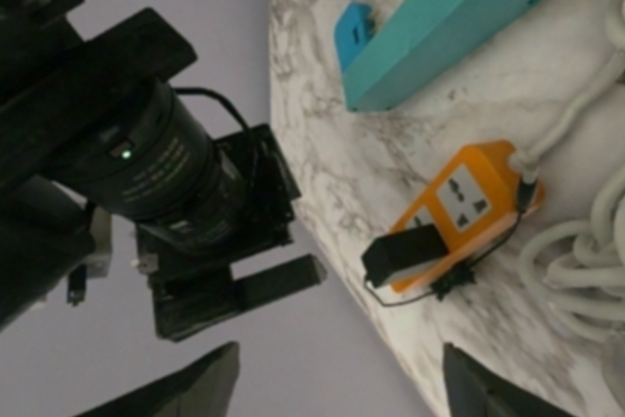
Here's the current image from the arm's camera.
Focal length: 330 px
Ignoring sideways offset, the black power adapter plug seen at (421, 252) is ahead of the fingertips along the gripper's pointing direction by 83 millimetres.
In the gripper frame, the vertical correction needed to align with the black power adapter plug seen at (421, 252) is 45 millimetres up.
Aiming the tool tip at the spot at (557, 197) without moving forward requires 123 millimetres right and 78 millimetres up.
